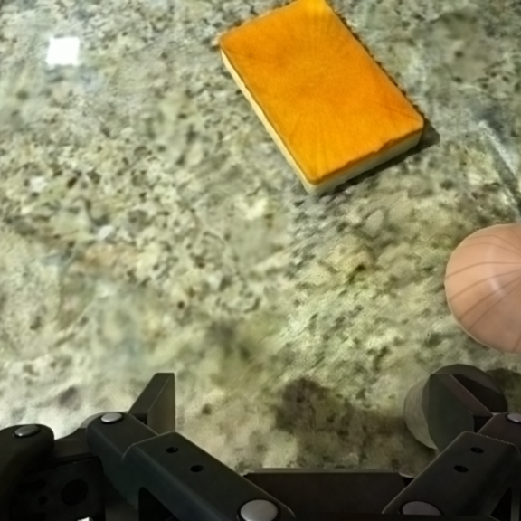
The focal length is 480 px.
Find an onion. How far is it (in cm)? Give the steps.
Pixel: (516, 298)
Edges: (517, 223), (517, 354)
Apparent span = 354 − 223 = 131 px
True span ≈ 5.3 cm
Depth = focal length × true span ÷ apparent span = 480 × 5.3 ÷ 131 = 19.4 cm
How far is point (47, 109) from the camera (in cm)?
29.3
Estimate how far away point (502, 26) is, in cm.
29.1
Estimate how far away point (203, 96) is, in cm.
28.8
